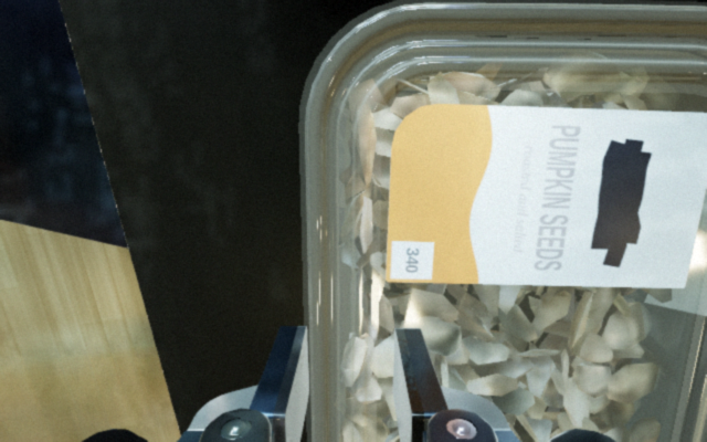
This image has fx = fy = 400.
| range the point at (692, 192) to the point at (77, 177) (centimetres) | 54.6 |
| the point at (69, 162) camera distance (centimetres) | 46.2 |
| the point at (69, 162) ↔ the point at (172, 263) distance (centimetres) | 37.6 |
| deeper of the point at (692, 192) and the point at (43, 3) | point at (43, 3) |
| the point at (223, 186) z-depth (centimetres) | 18.0 |
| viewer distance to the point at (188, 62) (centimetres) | 16.8 |
